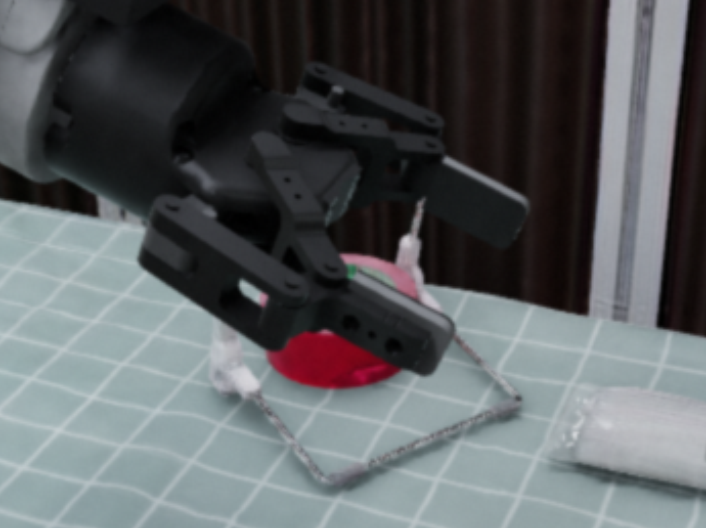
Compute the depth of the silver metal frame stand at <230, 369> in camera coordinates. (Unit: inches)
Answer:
The camera is 33.4 inches from the silver metal frame stand at <230, 369>.
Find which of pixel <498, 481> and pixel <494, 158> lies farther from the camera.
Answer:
Pixel <494, 158>.
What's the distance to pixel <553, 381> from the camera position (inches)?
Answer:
About 34.4 inches.
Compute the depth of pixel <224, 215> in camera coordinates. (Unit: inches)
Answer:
About 18.3 inches.
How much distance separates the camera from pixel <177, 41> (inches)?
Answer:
Its depth is about 18.4 inches.
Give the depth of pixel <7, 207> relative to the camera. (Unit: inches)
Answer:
43.4 inches, roughly.
